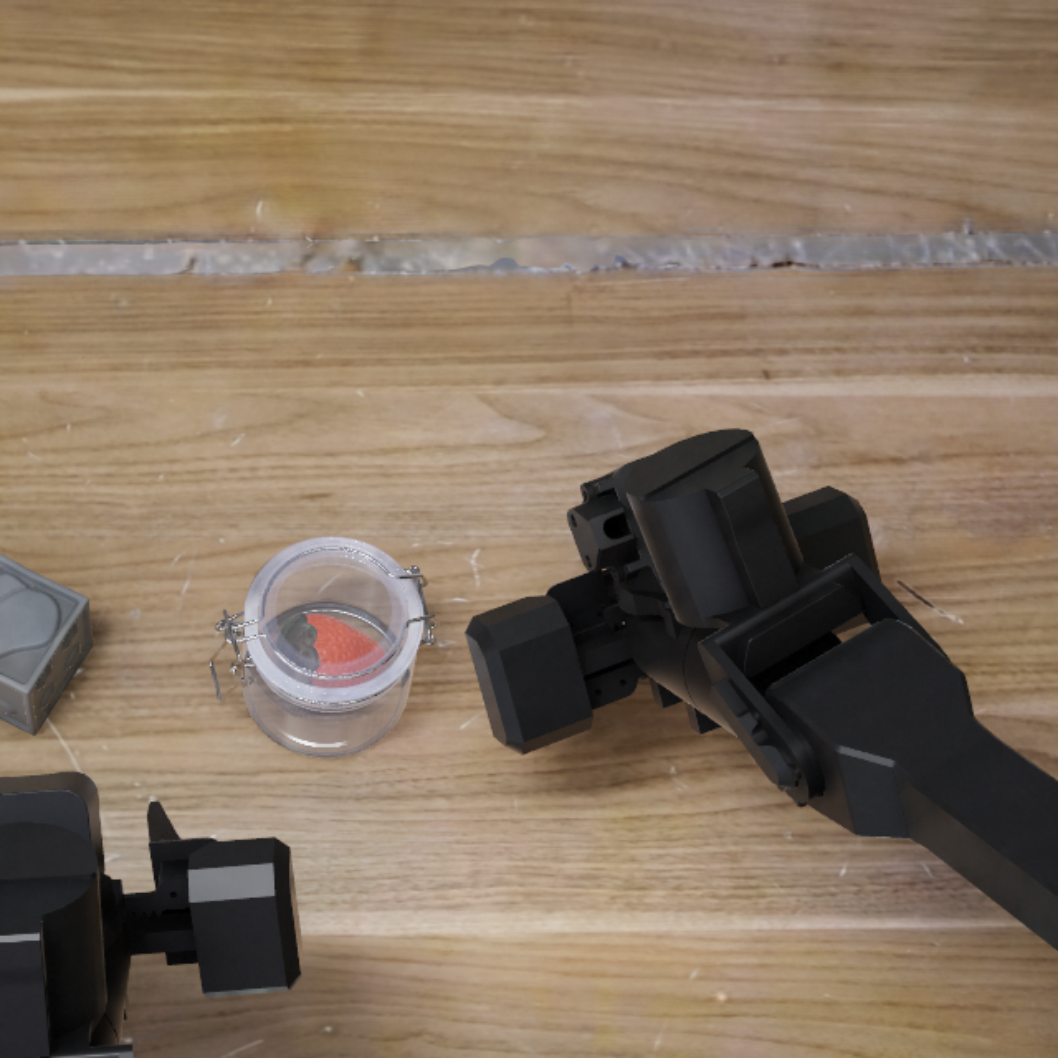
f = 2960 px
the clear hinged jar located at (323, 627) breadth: 0.09 m
